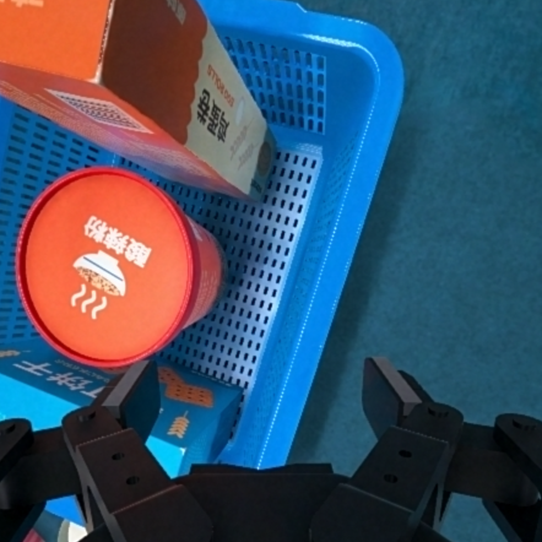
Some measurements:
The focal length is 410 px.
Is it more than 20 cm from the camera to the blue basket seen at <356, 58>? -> Yes.
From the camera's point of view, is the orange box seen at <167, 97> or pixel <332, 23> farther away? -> Pixel <332, 23>.
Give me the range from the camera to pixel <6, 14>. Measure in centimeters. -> Around 13.3 cm.
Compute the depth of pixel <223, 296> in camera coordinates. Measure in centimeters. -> Around 35.3 cm.
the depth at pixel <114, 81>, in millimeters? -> Around 134 mm.
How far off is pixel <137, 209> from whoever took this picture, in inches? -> Around 9.5 in.
